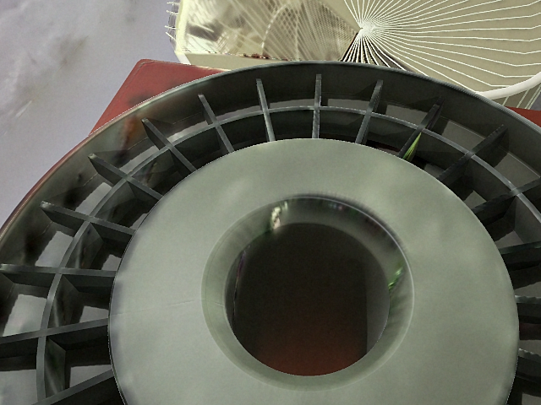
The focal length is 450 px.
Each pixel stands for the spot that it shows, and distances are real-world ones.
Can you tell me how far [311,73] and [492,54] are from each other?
1.490ft

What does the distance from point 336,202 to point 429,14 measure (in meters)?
0.572

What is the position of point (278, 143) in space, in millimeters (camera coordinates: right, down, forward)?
(2, -15, 112)

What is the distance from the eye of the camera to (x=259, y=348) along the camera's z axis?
0.142 meters

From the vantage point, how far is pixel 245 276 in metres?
0.108

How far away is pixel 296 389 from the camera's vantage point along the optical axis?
0.078 meters

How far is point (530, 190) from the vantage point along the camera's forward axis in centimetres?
10.3

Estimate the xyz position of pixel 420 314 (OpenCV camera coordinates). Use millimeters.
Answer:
(28, 21, 84)

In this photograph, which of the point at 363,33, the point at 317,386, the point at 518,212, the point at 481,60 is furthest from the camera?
the point at 363,33

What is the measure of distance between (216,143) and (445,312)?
0.239 ft

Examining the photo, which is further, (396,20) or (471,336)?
(396,20)

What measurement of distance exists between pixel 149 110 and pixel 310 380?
3.25 inches

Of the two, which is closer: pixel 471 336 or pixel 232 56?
pixel 471 336

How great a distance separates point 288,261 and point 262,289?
0.011m

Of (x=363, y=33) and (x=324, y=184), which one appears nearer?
(x=324, y=184)

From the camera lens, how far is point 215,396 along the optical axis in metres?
0.078

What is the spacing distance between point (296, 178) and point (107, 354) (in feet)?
0.185

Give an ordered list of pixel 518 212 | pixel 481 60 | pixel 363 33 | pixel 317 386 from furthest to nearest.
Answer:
1. pixel 363 33
2. pixel 481 60
3. pixel 518 212
4. pixel 317 386

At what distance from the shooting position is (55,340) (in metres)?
0.091

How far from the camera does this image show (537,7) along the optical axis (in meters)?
0.533

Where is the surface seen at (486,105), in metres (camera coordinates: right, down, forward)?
(0.055, -0.025, 0.115)

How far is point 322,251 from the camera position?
0.367ft

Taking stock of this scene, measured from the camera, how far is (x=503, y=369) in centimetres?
7.7
